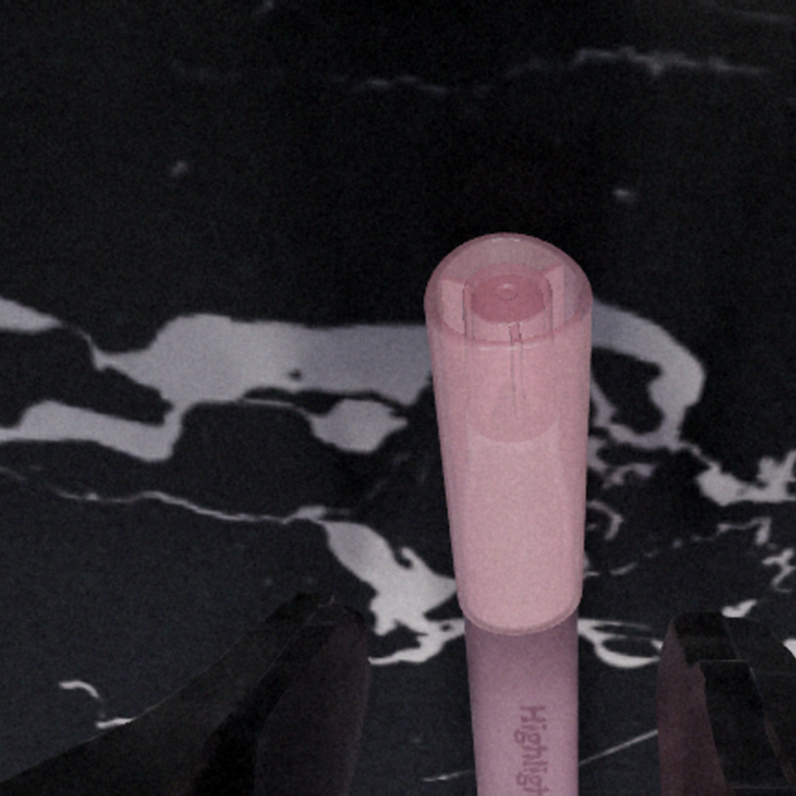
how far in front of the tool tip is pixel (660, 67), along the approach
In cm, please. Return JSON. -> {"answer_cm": 1.0}
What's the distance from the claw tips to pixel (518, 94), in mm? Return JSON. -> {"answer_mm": 47}
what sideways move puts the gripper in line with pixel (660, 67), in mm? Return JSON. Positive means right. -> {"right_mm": 11}
